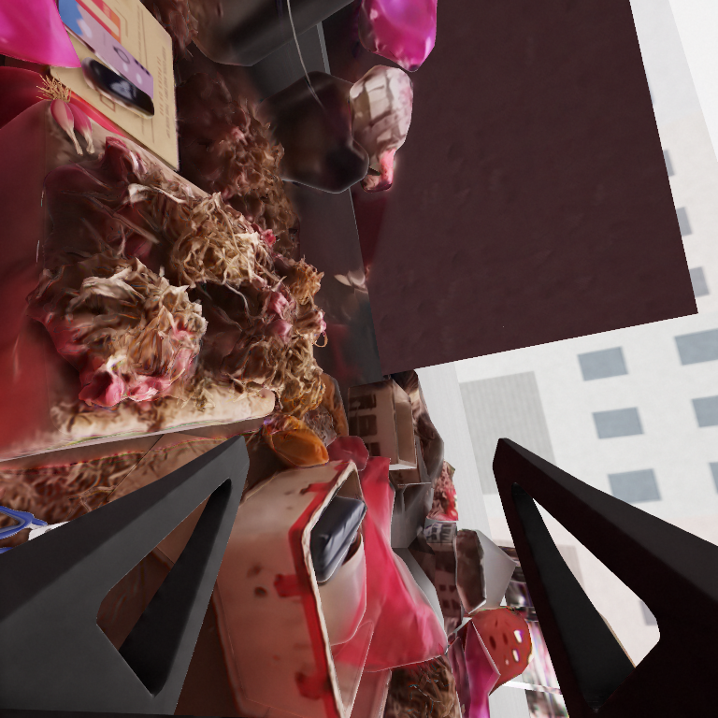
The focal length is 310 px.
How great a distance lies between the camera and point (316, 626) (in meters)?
0.67

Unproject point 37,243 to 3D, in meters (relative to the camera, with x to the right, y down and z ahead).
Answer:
(-0.364, -0.131, 0.355)

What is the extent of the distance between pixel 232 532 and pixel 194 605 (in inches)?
31.52

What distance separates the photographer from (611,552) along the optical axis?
0.198 feet

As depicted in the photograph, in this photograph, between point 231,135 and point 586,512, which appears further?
point 231,135

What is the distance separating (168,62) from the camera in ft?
2.50

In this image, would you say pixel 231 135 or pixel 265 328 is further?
pixel 231 135

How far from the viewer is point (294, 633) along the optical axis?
69.9cm

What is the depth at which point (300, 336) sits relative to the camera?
49.5 cm

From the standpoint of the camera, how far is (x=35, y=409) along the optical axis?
1.088 feet

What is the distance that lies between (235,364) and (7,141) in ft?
1.34

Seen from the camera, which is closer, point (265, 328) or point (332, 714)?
point (265, 328)

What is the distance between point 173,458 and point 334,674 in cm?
59.9

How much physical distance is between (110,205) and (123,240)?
0.07 m

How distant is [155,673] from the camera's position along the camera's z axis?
0.240 ft

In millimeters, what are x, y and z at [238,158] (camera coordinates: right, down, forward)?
(-331, -553, 863)

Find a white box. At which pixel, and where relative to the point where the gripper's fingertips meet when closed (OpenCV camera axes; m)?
(270, 573), offset (-0.202, 0.450, 0.590)

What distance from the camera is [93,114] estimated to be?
1.655 feet
